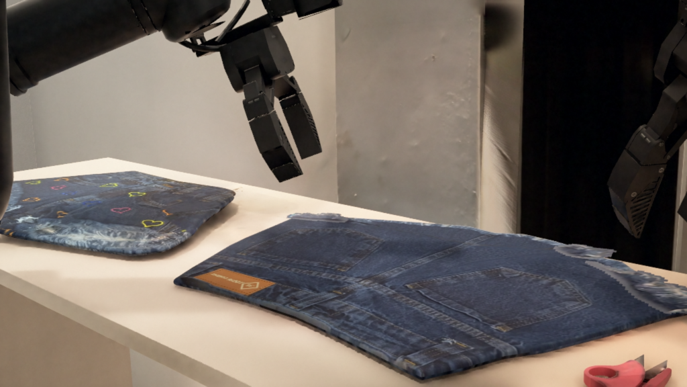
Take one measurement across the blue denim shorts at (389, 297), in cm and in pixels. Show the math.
Real span ≈ 41.3 cm
Edge pixels: (177, 277), (652, 323)
Span in pixels = √((652 - 177)² + (323 - 277)²) = 477 px
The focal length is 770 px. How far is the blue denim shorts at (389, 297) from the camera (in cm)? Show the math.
Depth = focal length × real span / span in pixels = 770 × 41.3 / 477 = 66.7 cm
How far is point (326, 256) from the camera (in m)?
0.773
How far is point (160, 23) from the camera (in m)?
0.751
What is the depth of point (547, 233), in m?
1.075
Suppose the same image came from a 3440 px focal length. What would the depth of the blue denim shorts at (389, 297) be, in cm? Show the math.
Depth = focal length × real span / span in pixels = 3440 × 41.3 / 477 = 297.8 cm
